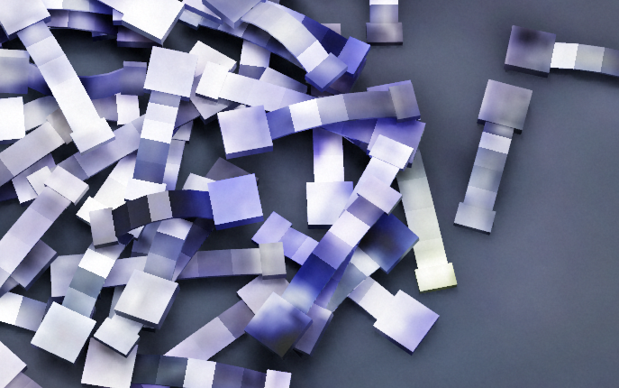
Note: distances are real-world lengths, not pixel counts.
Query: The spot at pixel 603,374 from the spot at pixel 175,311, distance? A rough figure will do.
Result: Straight line: 7 centimeters.
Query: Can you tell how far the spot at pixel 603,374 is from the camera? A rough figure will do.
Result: It's 28 centimeters away.
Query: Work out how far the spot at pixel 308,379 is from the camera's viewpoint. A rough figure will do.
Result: Estimated at 28 centimeters.
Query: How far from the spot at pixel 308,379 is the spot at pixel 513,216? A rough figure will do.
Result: 4 centimeters
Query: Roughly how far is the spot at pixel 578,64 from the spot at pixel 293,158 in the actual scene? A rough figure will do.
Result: My estimate is 5 centimeters.
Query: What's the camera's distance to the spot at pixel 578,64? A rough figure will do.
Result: The spot at pixel 578,64 sits about 30 centimeters away.
